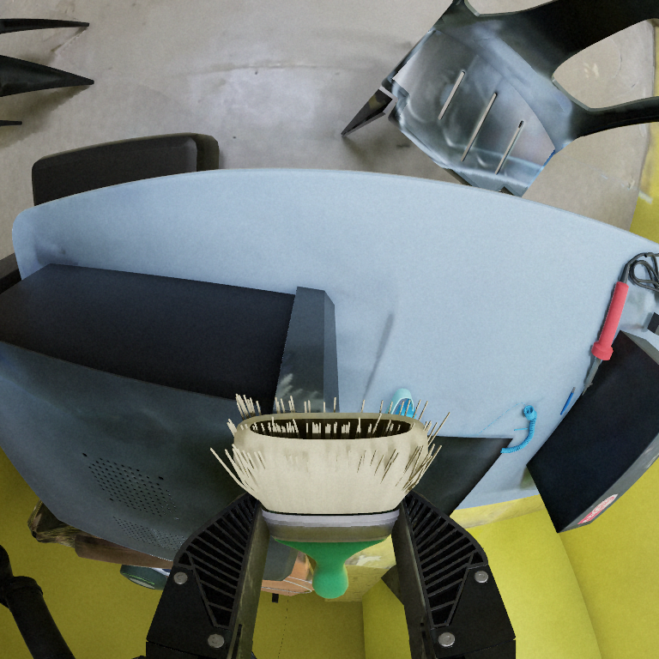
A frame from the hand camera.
depth of the chair near (x=530, y=99) (inches): 15.3
the red soldering iron near (x=615, y=307) distance to camera (inches): 12.0
camera-to-pixel (x=416, y=620) distance (inches): 2.6
measured depth of pixel (x=594, y=317) (inches): 13.0
the red soldering iron near (x=615, y=307)–the chair near (x=530, y=99) distance (inches): 15.2
more distant: the paint brush near (x=340, y=468) or pixel (x=530, y=460): pixel (x=530, y=460)
